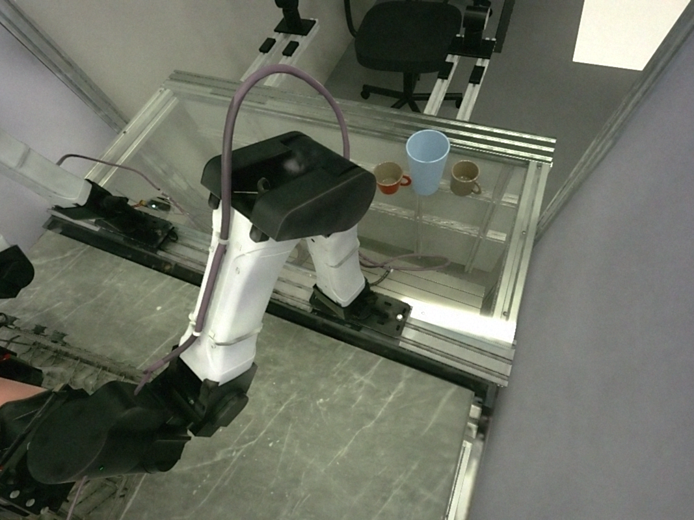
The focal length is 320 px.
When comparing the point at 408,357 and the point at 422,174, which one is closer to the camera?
the point at 408,357

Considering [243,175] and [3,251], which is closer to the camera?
[243,175]

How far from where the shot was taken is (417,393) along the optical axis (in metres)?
0.574

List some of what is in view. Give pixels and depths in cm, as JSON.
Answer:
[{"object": "small red cup", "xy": [392, 174], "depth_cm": 76.0}, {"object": "dark wire dish rack", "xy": [129, 370], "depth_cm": 58.5}, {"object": "pale blue cup", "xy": [432, 154], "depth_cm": 69.9}, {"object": "small beige cup", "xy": [464, 181], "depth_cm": 66.8}]

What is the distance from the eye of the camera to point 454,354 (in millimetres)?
589

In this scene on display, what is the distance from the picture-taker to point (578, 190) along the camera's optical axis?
0.490 meters

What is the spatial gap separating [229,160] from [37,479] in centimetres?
26.6

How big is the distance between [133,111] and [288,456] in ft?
3.863

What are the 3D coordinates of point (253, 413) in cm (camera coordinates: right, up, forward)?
(-17.0, -28.6, 61.3)

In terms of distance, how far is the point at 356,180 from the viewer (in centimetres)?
27.6

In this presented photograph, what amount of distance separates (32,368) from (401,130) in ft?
2.837

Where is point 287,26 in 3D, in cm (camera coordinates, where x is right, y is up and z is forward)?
(-20.0, 80.1, 111.7)

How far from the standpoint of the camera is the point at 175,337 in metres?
0.707

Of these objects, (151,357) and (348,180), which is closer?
(348,180)

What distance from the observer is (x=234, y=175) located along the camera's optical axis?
11.02 inches

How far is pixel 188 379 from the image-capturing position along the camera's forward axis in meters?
0.335

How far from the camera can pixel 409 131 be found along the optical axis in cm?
84.4

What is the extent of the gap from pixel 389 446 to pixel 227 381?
35.1cm
